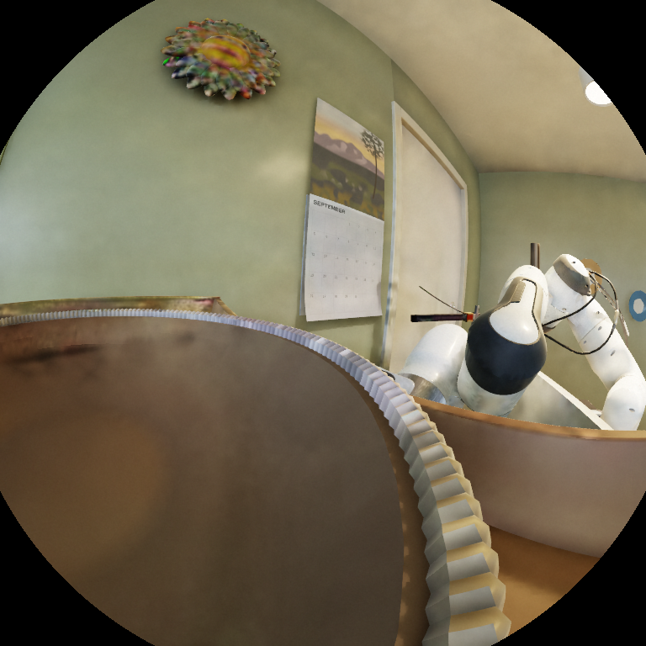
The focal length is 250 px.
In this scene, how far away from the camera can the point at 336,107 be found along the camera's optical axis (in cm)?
53.7

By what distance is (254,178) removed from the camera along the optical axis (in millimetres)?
443

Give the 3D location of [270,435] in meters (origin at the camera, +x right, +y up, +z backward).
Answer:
(-0.018, -0.038, -0.078)

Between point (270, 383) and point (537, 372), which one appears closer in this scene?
point (270, 383)

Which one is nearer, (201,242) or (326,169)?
(201,242)

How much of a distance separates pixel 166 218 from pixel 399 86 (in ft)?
3.69

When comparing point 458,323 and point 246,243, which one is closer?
point 246,243

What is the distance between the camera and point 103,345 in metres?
0.13

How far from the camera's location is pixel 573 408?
15.9 centimetres

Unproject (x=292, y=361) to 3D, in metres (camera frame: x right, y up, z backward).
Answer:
(-0.013, -0.016, -0.104)

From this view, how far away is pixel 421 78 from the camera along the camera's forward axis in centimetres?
75.9

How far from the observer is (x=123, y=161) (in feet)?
0.87

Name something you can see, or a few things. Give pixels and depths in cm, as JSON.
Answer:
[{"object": "sun wall decoration", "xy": [247, 66], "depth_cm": 32.0}, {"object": "wall calendar", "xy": [336, 279], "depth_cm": 62.8}]

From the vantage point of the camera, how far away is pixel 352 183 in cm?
61.4

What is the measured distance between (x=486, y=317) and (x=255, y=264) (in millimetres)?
419

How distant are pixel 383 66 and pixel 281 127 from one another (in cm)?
75.2

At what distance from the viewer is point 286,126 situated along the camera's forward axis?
458mm

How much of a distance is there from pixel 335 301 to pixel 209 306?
363 millimetres
